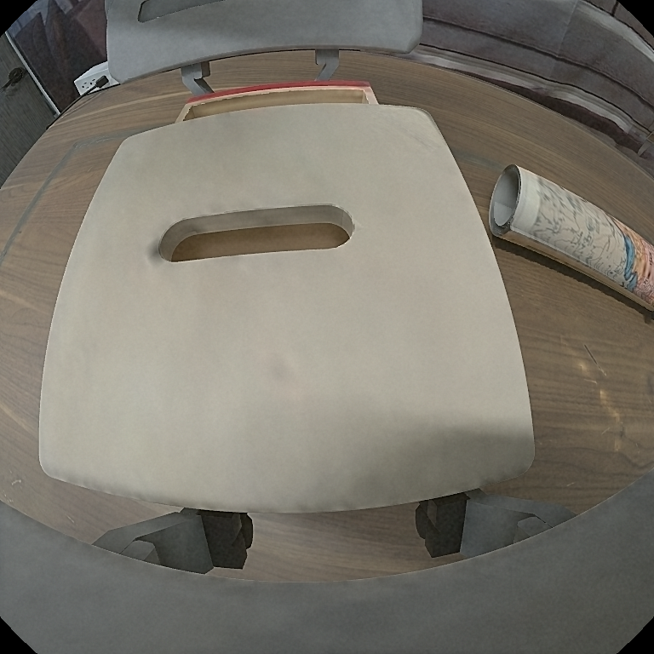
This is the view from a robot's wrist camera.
distance, fingertips to the rolled map at (630,259): 294 millimetres.
point (620,299) depth along approach from the fingertips: 113 millimetres.
point (620,299) left/right from fingers: 304 millimetres right.
range to point (535,410) from gripper tips: 173 millimetres.
distance camera to point (407,95): 295 millimetres.
point (407,95) alignment move from the gripper's centerline: 104 millimetres right, 366 millimetres up.
